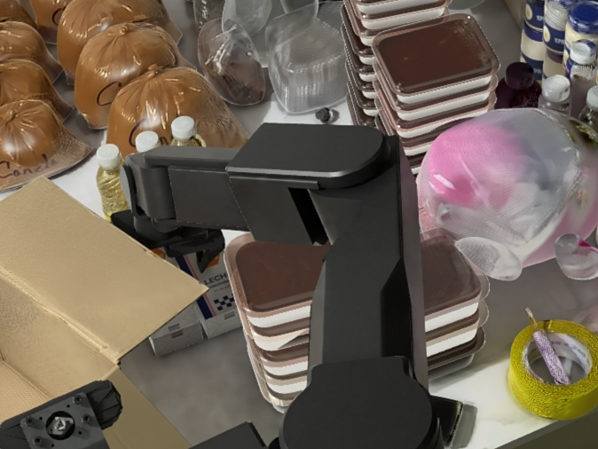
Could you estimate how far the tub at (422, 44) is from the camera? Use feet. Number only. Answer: 5.5
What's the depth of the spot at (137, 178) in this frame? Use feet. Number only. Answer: 5.0
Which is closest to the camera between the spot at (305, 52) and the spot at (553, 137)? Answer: spot at (553, 137)
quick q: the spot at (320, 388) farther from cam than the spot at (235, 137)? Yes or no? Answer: No.
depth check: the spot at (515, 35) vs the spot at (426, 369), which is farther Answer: spot at (515, 35)
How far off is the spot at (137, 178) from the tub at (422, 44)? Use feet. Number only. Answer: 1.3
